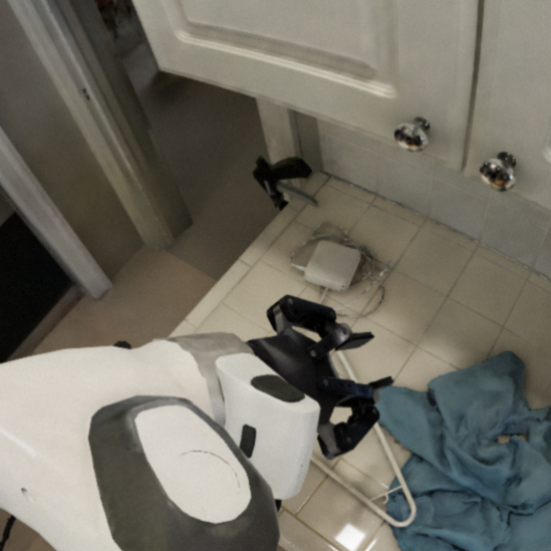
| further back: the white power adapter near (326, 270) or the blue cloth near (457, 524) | the white power adapter |
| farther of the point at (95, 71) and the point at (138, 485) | the point at (95, 71) |
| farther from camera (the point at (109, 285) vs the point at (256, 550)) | the point at (109, 285) |
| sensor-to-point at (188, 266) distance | 2.164 m |
